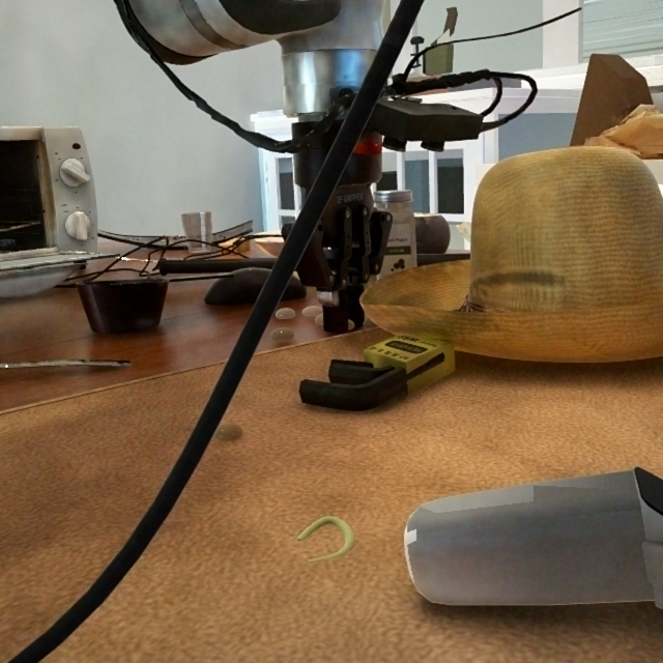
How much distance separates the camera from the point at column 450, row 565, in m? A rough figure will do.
0.28
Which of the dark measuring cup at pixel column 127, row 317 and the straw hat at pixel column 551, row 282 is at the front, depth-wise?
straw hat
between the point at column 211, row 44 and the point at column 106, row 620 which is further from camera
point at column 211, row 44
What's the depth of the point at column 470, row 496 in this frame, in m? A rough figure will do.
0.30
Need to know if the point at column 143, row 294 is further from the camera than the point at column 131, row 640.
Yes.
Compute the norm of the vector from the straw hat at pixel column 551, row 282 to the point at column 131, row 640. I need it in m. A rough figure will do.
0.43
